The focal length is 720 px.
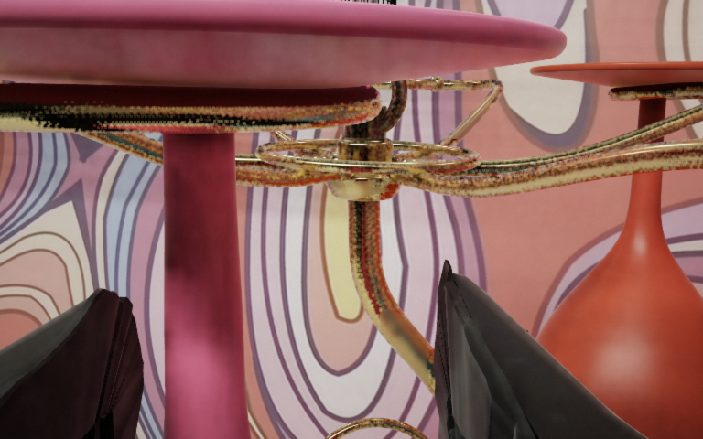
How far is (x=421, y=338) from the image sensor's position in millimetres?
193

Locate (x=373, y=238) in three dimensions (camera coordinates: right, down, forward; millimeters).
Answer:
(6, 5, 184)

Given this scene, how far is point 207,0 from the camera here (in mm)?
40

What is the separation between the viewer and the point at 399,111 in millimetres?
175

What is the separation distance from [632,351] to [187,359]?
168 mm

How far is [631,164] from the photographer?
3.94 inches

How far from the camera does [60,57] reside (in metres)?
0.049

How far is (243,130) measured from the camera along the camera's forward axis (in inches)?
2.51

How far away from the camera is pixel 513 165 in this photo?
0.180 meters

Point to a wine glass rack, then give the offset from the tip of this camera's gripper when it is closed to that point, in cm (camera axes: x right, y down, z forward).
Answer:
[355, 169], offset (0.9, -2.4, 7.0)

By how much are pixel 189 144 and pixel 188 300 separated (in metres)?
0.017

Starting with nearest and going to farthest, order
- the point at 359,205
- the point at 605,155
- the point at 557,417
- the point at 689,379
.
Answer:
the point at 557,417
the point at 605,155
the point at 359,205
the point at 689,379

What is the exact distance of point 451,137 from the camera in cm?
22.2

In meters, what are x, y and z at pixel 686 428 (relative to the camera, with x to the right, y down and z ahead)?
(0.095, 0.059, 0.204)

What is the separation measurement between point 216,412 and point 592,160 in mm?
65

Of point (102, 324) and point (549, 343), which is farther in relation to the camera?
point (549, 343)

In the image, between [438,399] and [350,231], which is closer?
[438,399]

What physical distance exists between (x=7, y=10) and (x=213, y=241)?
1.57 inches
